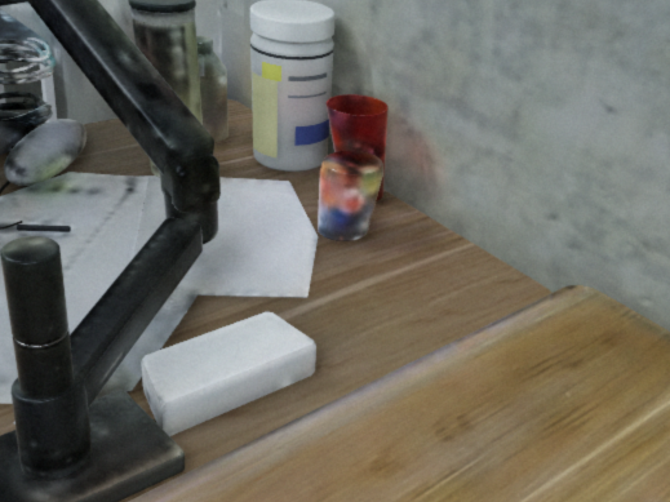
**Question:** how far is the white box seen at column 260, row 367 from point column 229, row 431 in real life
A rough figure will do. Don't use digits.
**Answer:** two inches

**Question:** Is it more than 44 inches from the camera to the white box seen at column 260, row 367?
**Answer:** no

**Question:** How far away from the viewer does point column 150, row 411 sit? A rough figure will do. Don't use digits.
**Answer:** thirty inches

